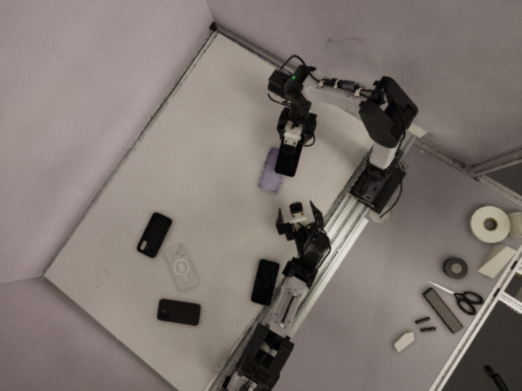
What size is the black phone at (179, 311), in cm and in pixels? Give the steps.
Physical span ≈ 14.7 cm
Opposite edges: (158, 308), (199, 315)
Span in the image = √((199 − 158)² + (315 − 308)²) = 42 px
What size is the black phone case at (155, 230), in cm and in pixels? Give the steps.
Physical span ≈ 15.5 cm
Opposite edges: (144, 254), (163, 215)
Span in the image = √((163 − 144)² + (254 − 215)²) = 43 px
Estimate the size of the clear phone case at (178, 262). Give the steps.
Physical span ≈ 15.2 cm
Opposite edges: (172, 246), (189, 287)
Span in the image = √((189 − 172)² + (287 − 246)²) = 44 px
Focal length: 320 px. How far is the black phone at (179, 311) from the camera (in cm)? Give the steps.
Depth = focal length × physical span / span in the image = 320 × 14.7 / 42 = 112.0 cm
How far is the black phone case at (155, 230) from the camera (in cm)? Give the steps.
Depth = focal length × physical span / span in the image = 320 × 15.5 / 43 = 115.3 cm
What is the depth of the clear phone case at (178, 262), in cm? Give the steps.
Depth = focal length × physical span / span in the image = 320 × 15.2 / 44 = 110.5 cm
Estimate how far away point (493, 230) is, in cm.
99.7
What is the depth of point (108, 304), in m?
1.13
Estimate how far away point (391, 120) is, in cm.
67.4
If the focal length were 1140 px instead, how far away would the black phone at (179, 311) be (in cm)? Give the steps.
Depth = focal length × physical span / span in the image = 1140 × 14.7 / 42 = 399.0 cm
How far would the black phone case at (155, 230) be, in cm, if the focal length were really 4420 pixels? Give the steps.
Depth = focal length × physical span / span in the image = 4420 × 15.5 / 43 = 1593.3 cm
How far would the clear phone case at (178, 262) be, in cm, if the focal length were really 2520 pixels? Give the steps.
Depth = focal length × physical span / span in the image = 2520 × 15.2 / 44 = 870.5 cm
